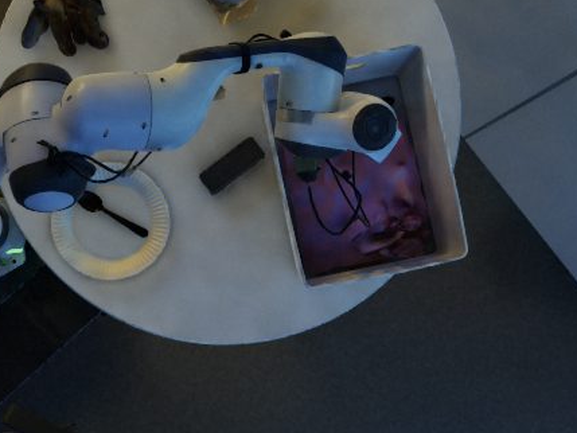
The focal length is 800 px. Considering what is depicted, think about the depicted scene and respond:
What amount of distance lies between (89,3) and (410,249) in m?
0.761

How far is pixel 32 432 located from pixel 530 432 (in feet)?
6.432

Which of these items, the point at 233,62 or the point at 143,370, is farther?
the point at 143,370

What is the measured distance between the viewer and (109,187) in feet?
4.994

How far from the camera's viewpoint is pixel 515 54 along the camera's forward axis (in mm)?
2030

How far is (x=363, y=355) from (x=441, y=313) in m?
0.291

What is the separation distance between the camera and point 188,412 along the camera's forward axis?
2.578 metres

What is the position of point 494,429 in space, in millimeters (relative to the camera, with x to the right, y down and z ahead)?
(673, 699, 2650)

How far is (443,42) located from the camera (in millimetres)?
1599

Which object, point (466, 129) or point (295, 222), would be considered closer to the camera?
point (295, 222)

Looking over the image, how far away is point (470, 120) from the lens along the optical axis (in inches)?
100.67

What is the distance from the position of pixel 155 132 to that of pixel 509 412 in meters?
1.959

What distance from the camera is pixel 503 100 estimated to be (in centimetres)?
225.9

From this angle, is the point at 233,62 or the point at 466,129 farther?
the point at 466,129

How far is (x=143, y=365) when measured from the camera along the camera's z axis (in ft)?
8.456

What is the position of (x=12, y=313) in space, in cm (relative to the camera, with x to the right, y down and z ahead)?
(-59.5, 21.0, 169.5)

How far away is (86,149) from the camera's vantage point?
1.098 metres
